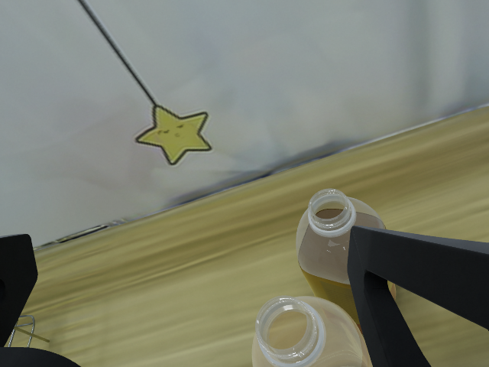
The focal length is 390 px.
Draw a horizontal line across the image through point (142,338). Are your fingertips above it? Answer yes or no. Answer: Yes.
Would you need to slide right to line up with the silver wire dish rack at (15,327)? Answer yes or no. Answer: No.
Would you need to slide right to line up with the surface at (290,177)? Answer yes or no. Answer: Yes.
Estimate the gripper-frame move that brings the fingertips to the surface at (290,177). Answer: 73 mm right / 99 mm down / 369 mm forward.
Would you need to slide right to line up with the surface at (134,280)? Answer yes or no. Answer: No.
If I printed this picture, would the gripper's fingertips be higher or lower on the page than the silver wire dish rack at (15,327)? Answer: Higher.
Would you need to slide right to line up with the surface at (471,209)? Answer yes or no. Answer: Yes.
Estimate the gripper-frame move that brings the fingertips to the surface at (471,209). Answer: 239 mm right / 97 mm down / 260 mm forward.
